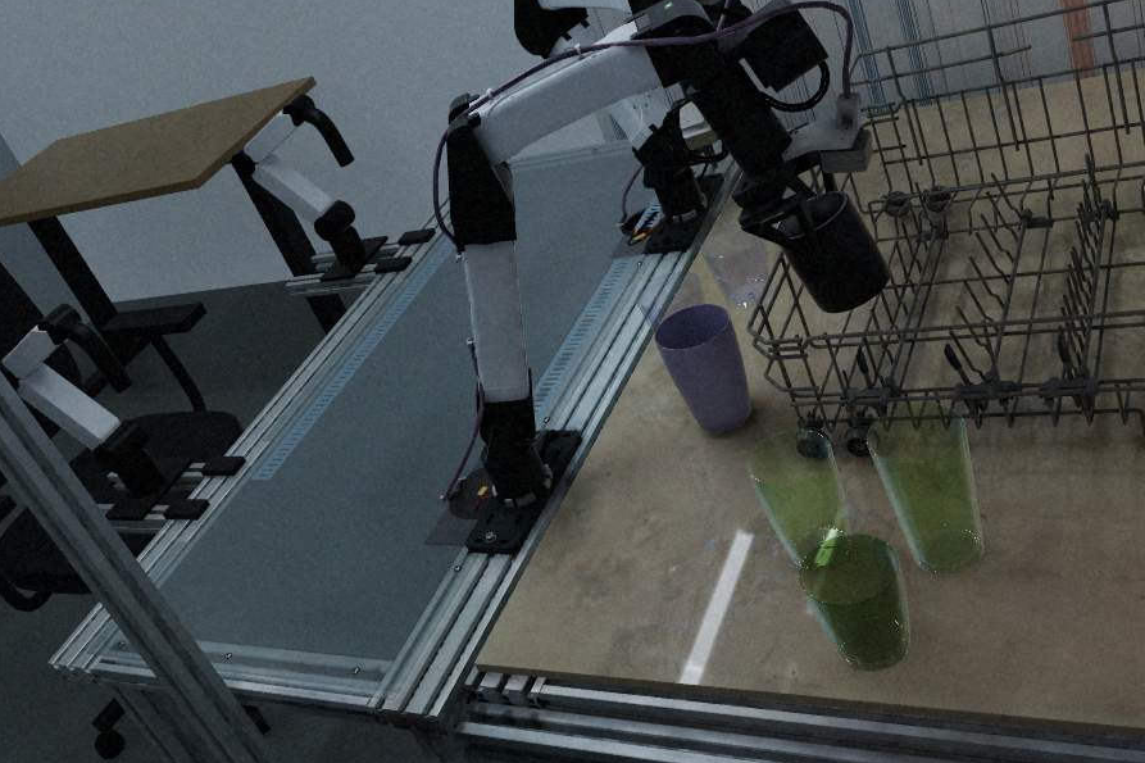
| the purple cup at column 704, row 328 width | 79 mm. |
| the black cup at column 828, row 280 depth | 1209 mm. |
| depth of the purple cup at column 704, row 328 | 1380 mm. |
